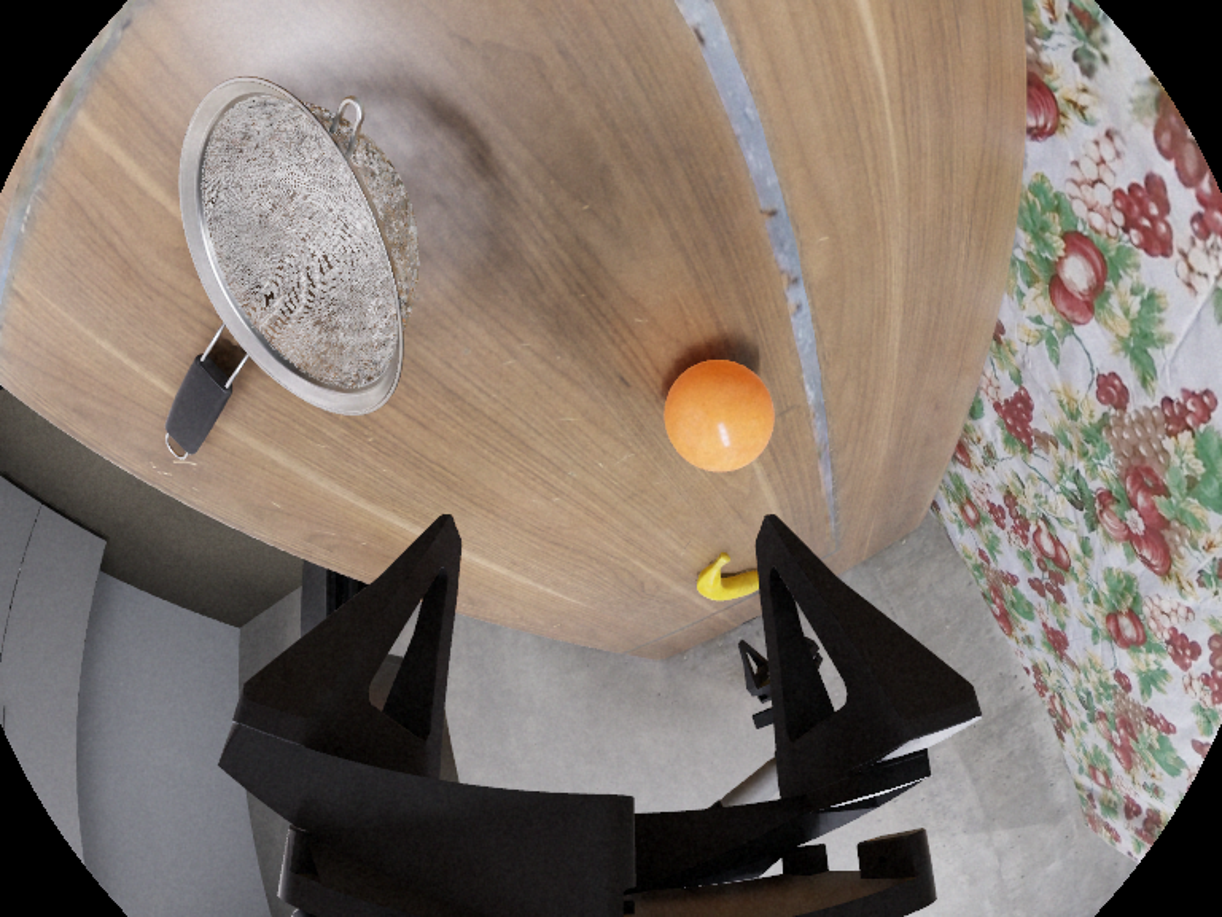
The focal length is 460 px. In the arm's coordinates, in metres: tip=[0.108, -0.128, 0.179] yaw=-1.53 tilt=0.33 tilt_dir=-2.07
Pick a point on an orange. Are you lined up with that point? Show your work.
Orange: pixel (699, 411)
Going straight down, the gripper lands at: (525, 268)
Offset right in the picture ≈ 0.088 m
Offset up in the picture ≈ -0.083 m
Picture right, in the arm's axes = (cos(yaw), sin(yaw)) = (cos(-1.53), sin(-1.53)) = (0.041, -0.999)
Picture up, in the arm's axes = (-sin(yaw), cos(yaw)) = (0.999, 0.041)
Move = offset right × picture right + offset up × picture up = 0.088 × (0.041, -0.999) + (-0.083) × (0.999, 0.041) = (-0.079, -0.091) m
New position = tip + move = (0.108, -0.128) + (-0.079, -0.091) = (0.029, -0.219) m
Distance to move = √((-0.079)² + (-0.091)²) = 0.121 m
Lined up (within 0.02 m)? 0.121 ≥ 0.02, so no
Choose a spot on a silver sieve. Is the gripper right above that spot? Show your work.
Silver sieve: pixel (207, 400)
Going straight down, the gripper lands at: (525, 268)
Offset right in the picture ≈ -0.192 m
Offset up in the picture ≈ -0.011 m
Picture right, in the arm's axes = (cos(yaw), sin(yaw)) = (cos(-1.53), sin(-1.53)) = (0.041, -0.999)
Picture up, in the arm's axes = (-sin(yaw), cos(yaw)) = (0.999, 0.041)
Move = offset right × picture right + offset up × picture up = -0.192 × (0.041, -0.999) + (-0.011) × (0.999, 0.041) = (-0.019, 0.191) m
New position = tip + move = (0.108, -0.128) + (-0.019, 0.191) = (0.089, 0.063) m
Distance to move = √((-0.019)² + 0.191²) = 0.192 m
Lined up (within 0.02 m)? 0.192 ≥ 0.02, so no
